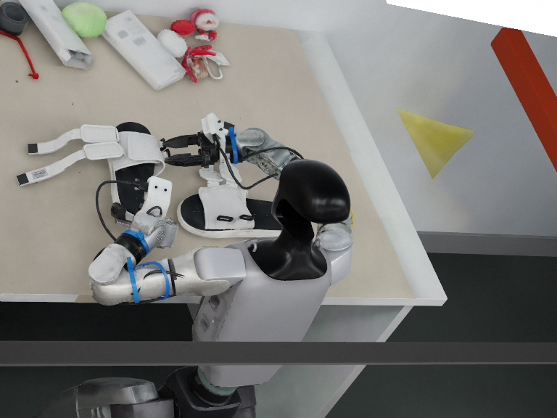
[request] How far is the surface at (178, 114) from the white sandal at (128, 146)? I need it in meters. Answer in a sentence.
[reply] In the real scene, the surface at (178, 114) and the white sandal at (128, 146) are separated by 0.31 m, point to point.
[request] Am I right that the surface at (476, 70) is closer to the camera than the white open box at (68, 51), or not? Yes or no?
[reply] No
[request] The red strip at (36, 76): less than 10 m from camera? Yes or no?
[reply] Yes
